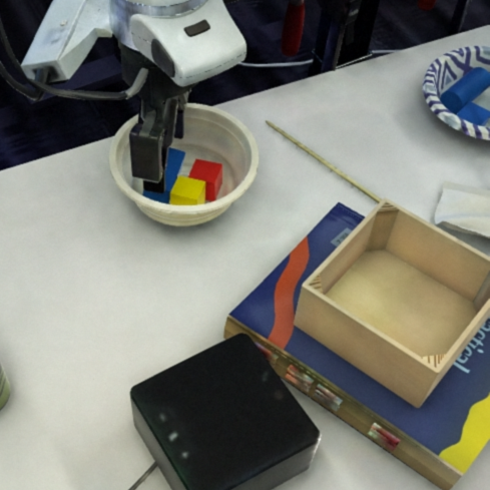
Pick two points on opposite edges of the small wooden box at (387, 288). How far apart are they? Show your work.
Physical size ≈ 13.5 cm
Edge pixels: (333, 251), (468, 343)
Size in the image = √((468 − 333)² + (343 − 251)²) = 163 px
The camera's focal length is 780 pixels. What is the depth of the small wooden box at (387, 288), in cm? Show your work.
Depth = focal length × physical size ÷ size in the image = 780 × 13.5 ÷ 163 = 64.6 cm
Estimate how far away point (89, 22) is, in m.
0.664
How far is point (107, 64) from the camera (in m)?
1.985
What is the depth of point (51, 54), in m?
0.641
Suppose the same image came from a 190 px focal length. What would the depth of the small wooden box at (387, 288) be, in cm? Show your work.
Depth = focal length × physical size ÷ size in the image = 190 × 13.5 ÷ 163 = 15.7 cm
